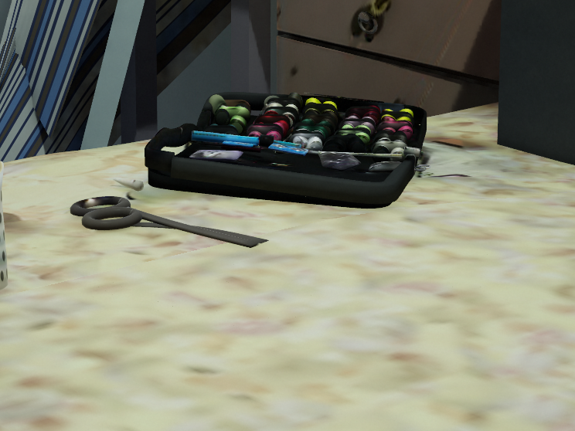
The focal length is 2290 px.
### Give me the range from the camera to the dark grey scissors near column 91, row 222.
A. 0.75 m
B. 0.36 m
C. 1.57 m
C

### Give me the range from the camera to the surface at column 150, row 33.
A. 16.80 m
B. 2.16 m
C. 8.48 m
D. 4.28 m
B

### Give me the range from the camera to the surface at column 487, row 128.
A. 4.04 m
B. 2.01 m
B

